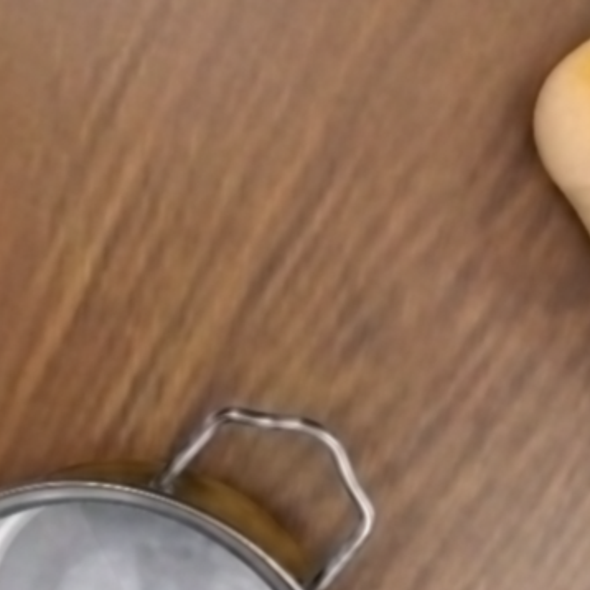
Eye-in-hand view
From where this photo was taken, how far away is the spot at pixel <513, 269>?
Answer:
About 16.1 centimeters.
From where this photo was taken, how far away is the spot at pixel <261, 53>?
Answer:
About 16.0 centimeters.
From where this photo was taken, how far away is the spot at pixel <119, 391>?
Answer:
About 17.5 centimeters.
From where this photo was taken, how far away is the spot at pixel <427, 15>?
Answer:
About 15.5 centimeters.
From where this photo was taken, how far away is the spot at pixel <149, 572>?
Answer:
About 18.0 centimeters.
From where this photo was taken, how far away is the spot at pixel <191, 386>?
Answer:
About 17.3 centimeters.
